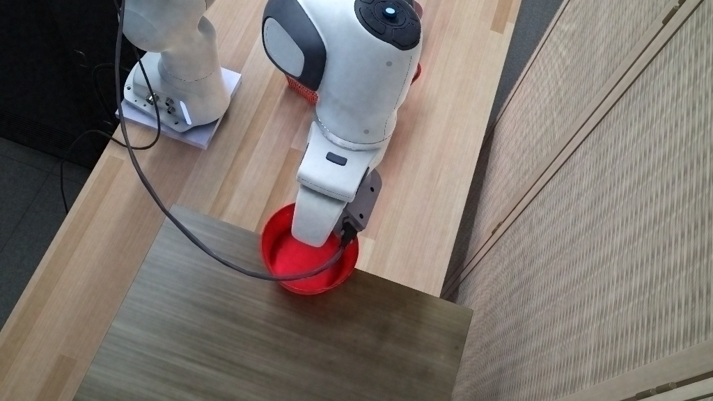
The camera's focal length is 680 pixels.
Query: Checking: how far is point <430, 74> from my camera right now in meters?
Result: 1.61
Query: Relative to the camera, is point <17, 20> farther off than point <548, 182>?
Result: yes
Query: Find the depth of point <255, 125>. (in meters)
Result: 1.50
Query: depth from camera for point <113, 246>
(in meters)
Result: 1.34
Query: I want the one farther from the camera, point <411, 165> or point <290, 38>.
Result: point <411, 165>
Query: What distance is there between point <17, 20> and point <255, 125> in meters?
Result: 0.58
